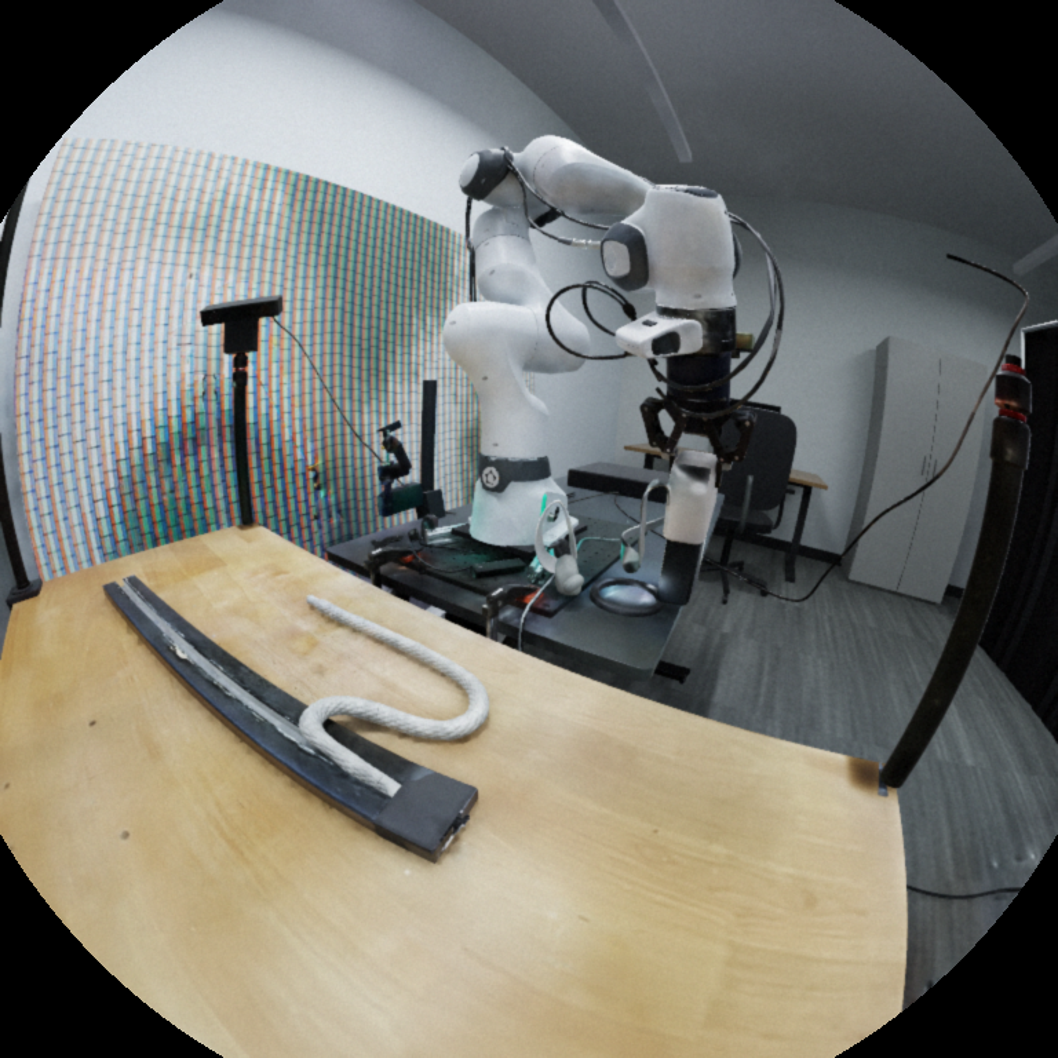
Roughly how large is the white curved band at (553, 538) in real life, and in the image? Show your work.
Physical size ≈ 12.2 cm
Edges: (547, 507), (565, 595)
Apparent size = sqrt((565 - 547)^2 + (595 - 507)^2) = 90 px
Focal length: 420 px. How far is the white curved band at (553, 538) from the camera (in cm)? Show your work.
Distance = focal length * physical size / apparent size = 420 * 12.2 / 90 = 56.9 cm
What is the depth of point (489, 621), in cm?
50.3
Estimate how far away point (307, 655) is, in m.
0.422
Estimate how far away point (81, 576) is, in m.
0.460
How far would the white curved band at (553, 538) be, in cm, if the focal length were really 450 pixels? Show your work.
Distance = focal length * physical size / apparent size = 450 * 12.2 / 90 = 61.0 cm
